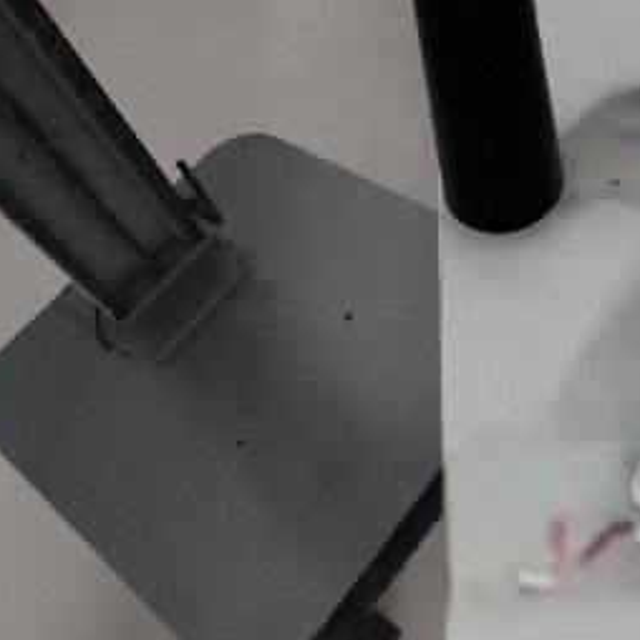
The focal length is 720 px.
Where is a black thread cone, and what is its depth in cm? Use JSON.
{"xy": [477, 6], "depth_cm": 19.3}
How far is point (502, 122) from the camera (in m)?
0.22
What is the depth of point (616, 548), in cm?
20.1
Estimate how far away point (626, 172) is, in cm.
26.9
